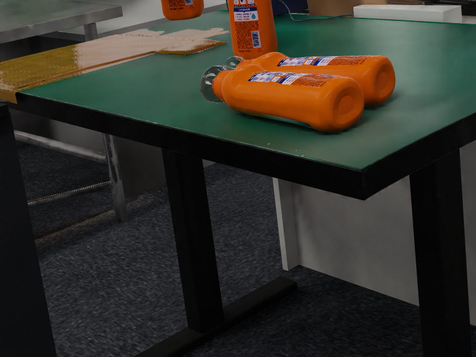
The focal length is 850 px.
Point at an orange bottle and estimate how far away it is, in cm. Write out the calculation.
Location: (280, 102)
Edges: (285, 121), (292, 72)
Span in pixels = √((292 − 285)² + (121 − 72)²) = 49 px
Actual span ≈ 7.6 cm
Distance from the camera = focal length × actual span / span in pixels = 850 × 7.6 / 49 = 131.8 cm
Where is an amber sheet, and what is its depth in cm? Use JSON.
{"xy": [98, 53], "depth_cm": 198.3}
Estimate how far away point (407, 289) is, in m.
2.281
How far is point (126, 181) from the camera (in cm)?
329.7
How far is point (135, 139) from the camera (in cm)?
142.0
